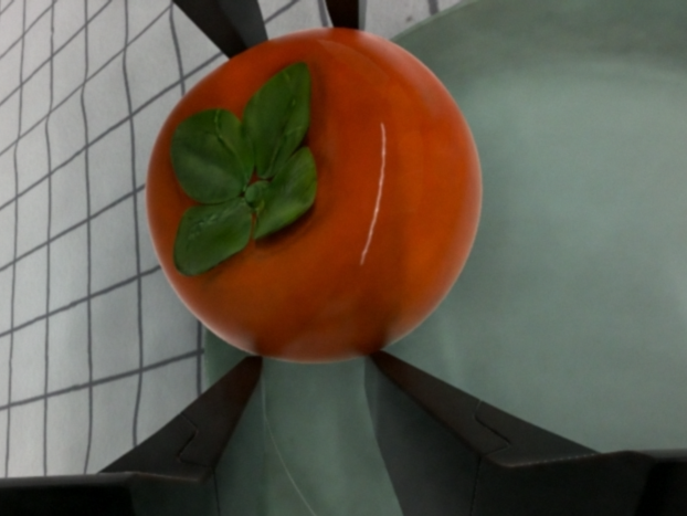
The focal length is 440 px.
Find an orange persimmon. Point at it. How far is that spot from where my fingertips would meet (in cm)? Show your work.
Where the fingertips would meet: pixel (313, 373), depth: about 10.9 cm
Orange persimmon: pixel (300, 186), depth: about 8.6 cm
Forward = object depth - fingertip depth = 8.6 - 10.9 = -2.3 cm
Right of the fingertips: about -0.4 cm
Down from the fingertips: about -3.9 cm
Distance = sqrt(forward^2 + right^2 + down^2) = sqrt((-2.3)^2 + (-0.4)^2 + (-3.9)^2) = 4.5 cm
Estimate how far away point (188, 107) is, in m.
0.109
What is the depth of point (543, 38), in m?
0.126
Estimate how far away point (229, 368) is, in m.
0.162
